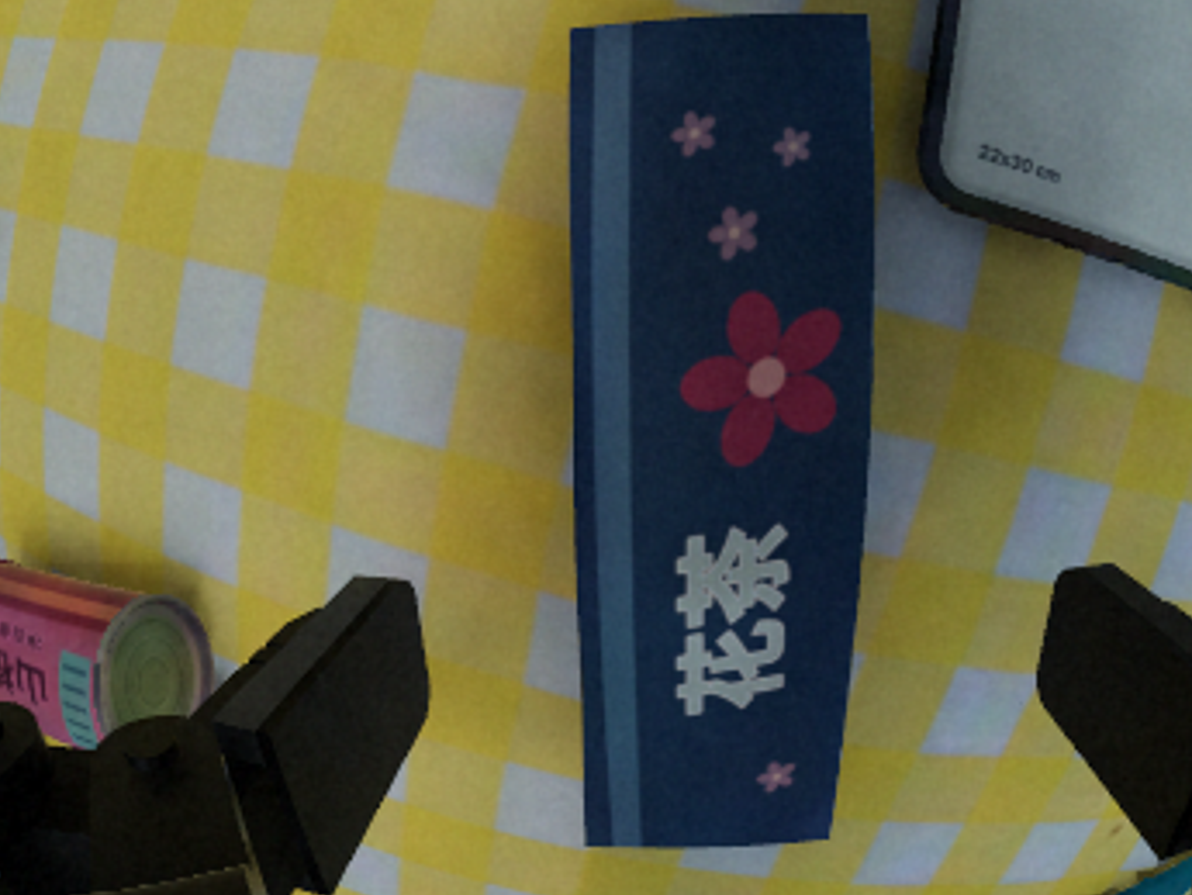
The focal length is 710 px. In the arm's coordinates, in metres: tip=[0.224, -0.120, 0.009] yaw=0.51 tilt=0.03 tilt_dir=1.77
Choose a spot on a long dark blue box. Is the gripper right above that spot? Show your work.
Long dark blue box: at (744, 364)
Spot straight below the gripper: (727, 556)
Error right in the picture ≈ 0.002 m
Error up in the picture ≈ 0.033 m
Picture right, in the arm's axes = (cos(yaw), sin(yaw)) = (cos(0.51), sin(0.51)) = (0.873, 0.488)
Picture up, in the arm's axes = (-sin(yaw), cos(yaw)) = (-0.488, 0.873)
Move = error right × picture right + error up × picture up = 0.002 × (0.873, 0.488) + 0.033 × (-0.488, 0.873) = (-0.014, 0.030) m
Goal = tip + move = (0.224, -0.120) + (-0.014, 0.030) = (0.210, -0.090) m
Length of the move = √((-0.014)² + 0.030²) = 0.033 m
Lined up (within 0.02 m)? 0.033 ≥ 0.02, so no
